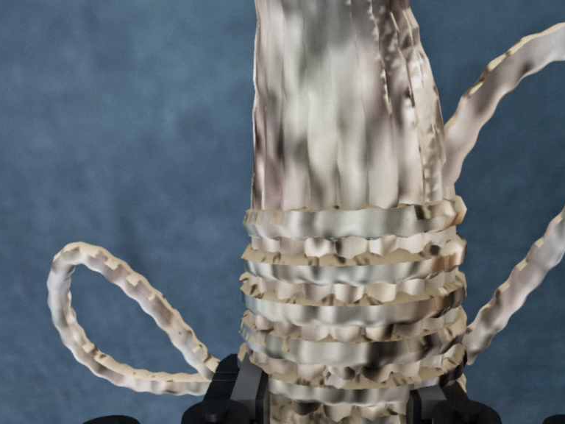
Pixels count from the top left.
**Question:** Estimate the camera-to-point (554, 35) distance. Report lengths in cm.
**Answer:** 9.7 cm

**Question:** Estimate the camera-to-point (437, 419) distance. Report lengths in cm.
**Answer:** 9.3 cm

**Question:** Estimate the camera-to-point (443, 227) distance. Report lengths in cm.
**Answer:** 9.9 cm

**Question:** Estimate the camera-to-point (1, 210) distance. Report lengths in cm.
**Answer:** 20.9 cm

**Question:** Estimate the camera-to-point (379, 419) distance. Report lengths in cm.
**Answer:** 10.9 cm

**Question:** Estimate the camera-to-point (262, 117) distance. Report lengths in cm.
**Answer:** 10.2 cm

